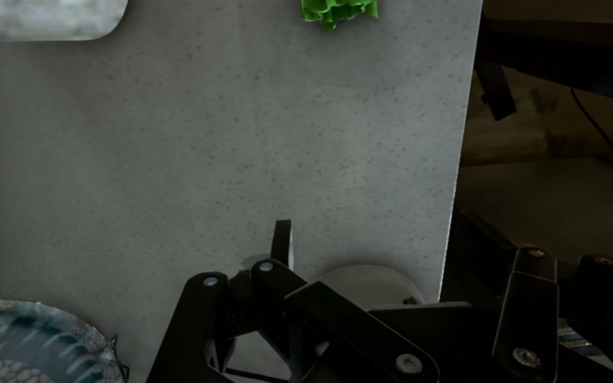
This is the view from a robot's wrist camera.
claw alignment to the surface at x=46, y=337 = Left: 33.3 cm, then down: 22.0 cm
the surface at x=49, y=325 vs the surface at x=372, y=11 gripper proximity = The surface at x=372, y=11
